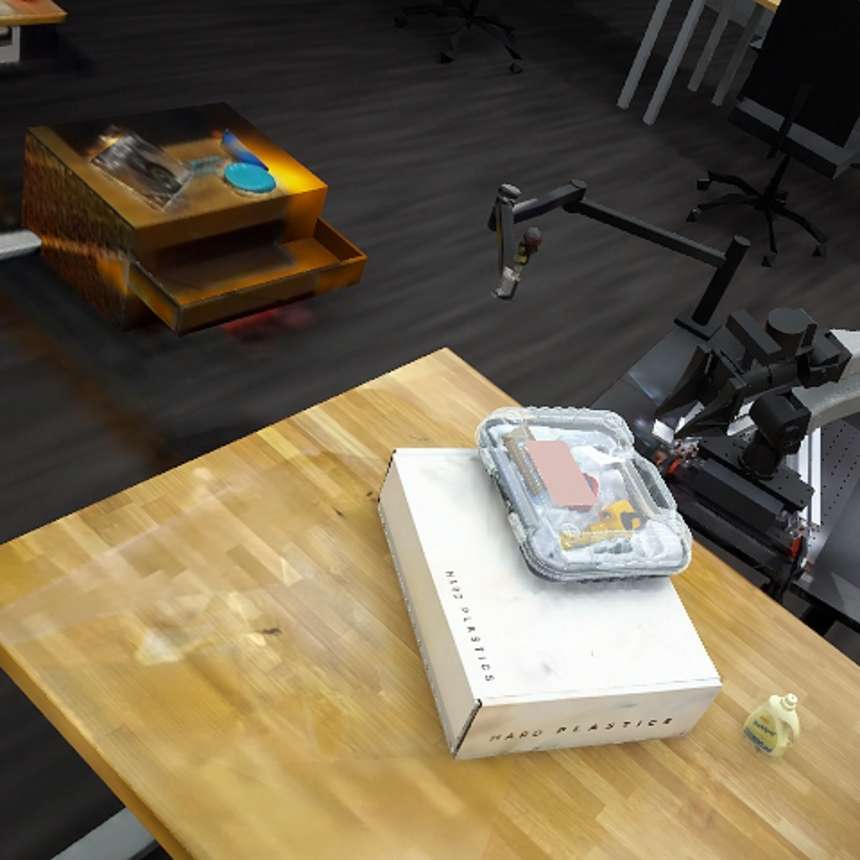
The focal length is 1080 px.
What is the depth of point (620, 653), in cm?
131.9
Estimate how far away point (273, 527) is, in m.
1.446
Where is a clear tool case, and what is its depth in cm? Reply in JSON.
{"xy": [563, 538], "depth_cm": 132.2}
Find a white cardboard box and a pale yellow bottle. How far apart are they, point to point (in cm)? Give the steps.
White cardboard box: pixel (506, 624), depth ≈ 129.6 cm
Pale yellow bottle: pixel (776, 721), depth ≈ 138.6 cm
Offset in the image plane ≈ 37.4 cm
Depth offset = 138.6 - 129.6 = 9.0 cm
Distance = sqrt(offset in the image plane^2 + depth offset^2) = sqrt(37.4^2 + 9.0^2) = 38.5 cm
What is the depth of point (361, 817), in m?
1.171
